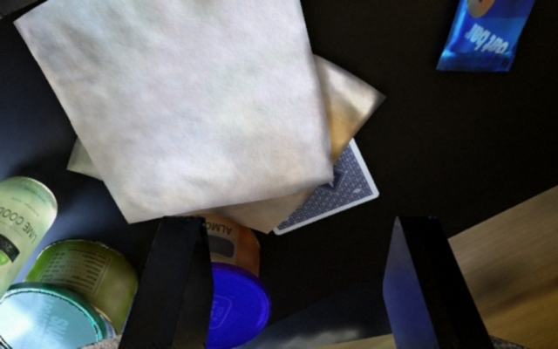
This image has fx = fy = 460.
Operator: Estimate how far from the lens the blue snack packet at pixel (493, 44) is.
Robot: Approx. 11 inches.
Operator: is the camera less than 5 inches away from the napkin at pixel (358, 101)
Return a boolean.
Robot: False
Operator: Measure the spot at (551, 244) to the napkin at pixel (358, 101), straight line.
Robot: Approx. 51 inches.
